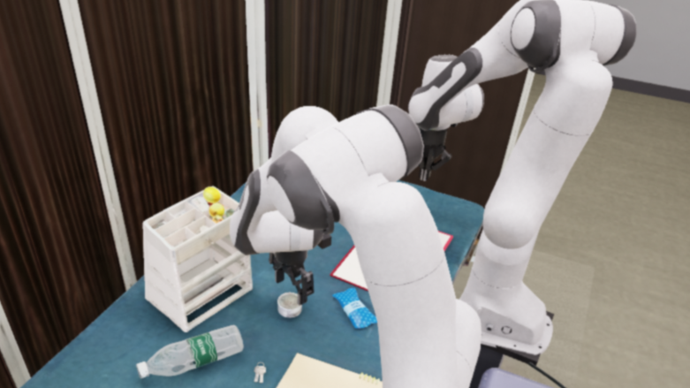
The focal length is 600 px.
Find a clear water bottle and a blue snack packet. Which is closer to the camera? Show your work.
Clear water bottle: at (231, 344), depth ≈ 130.0 cm
Blue snack packet: at (354, 308), depth ≈ 143.3 cm
Compare the depths: 130.0 < 143.3
Answer: clear water bottle
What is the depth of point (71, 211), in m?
1.921
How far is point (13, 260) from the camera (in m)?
1.733
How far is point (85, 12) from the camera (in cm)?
171.4
